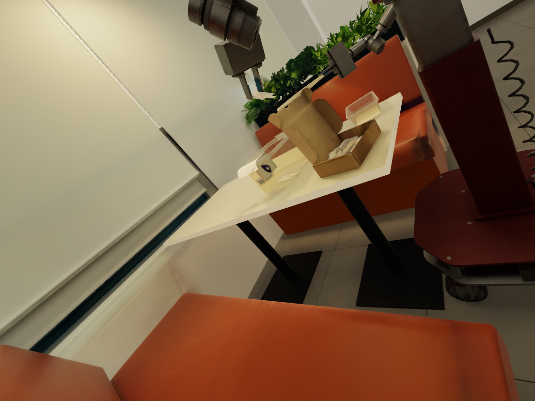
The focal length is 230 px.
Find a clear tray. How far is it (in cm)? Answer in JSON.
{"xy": [355, 110], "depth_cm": 105.6}
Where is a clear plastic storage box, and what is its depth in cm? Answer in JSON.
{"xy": [275, 162], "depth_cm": 82.6}
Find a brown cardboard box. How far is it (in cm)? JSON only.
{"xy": [314, 132], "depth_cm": 76.5}
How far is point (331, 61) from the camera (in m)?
1.114
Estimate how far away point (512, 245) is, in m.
0.661
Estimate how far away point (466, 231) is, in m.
0.777
